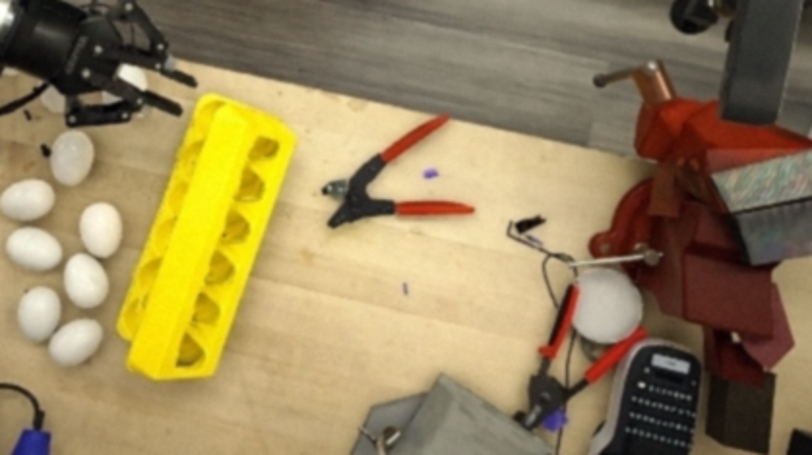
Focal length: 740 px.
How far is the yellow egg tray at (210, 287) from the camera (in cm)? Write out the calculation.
Actual span ≈ 28.9 cm
Edge pixels: (153, 379), (250, 106)
Apparent span = √((250 - 153)² + (379 - 106)²) = 290 px
Depth = focal length × actual span / apparent span = 740 × 28.9 / 290 = 73.7 cm
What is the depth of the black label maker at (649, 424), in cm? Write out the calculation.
Actual span ≈ 9.0 cm
Edge pixels: (606, 421), (695, 429)
Apparent span = √((695 - 606)² + (429 - 421)²) = 89 px
Depth = focal length × actual span / apparent span = 740 × 9.0 / 89 = 74.8 cm
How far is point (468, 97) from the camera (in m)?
1.765
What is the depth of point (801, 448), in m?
0.794
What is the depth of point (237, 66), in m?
1.800
